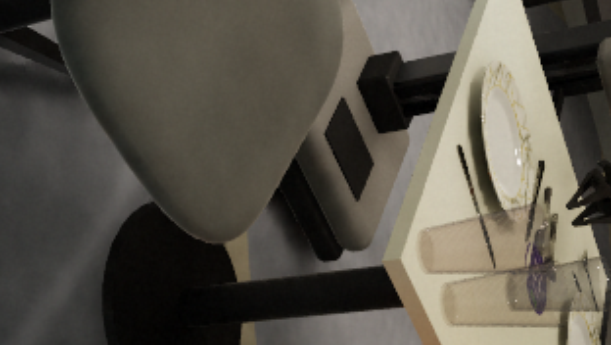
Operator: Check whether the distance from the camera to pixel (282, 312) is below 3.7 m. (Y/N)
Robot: Y
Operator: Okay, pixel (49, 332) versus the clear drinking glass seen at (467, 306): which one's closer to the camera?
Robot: the clear drinking glass seen at (467, 306)
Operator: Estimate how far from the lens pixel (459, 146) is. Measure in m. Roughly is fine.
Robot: 1.4 m
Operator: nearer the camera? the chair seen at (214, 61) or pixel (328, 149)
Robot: the chair seen at (214, 61)
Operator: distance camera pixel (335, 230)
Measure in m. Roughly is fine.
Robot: 2.4 m
